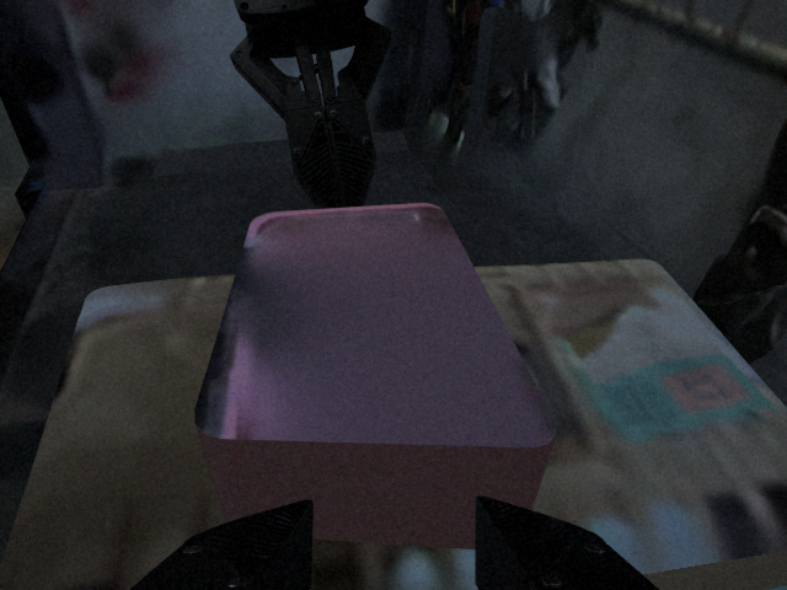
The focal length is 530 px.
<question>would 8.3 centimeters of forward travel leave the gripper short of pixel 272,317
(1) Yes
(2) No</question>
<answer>2</answer>
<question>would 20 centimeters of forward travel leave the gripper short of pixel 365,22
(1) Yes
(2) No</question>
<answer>2</answer>
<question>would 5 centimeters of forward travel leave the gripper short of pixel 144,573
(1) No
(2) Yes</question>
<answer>1</answer>
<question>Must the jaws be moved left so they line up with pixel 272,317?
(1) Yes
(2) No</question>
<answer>1</answer>
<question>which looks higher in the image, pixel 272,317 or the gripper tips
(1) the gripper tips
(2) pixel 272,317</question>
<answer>2</answer>
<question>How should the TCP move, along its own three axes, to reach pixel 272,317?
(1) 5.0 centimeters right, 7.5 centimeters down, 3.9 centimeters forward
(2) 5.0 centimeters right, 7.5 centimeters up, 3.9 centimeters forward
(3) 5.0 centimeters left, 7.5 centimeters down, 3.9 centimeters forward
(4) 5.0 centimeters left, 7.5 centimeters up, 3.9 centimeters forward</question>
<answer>4</answer>
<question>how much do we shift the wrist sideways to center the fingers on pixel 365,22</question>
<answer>1.7 centimeters left</answer>
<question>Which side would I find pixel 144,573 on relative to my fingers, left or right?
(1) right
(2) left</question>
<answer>2</answer>
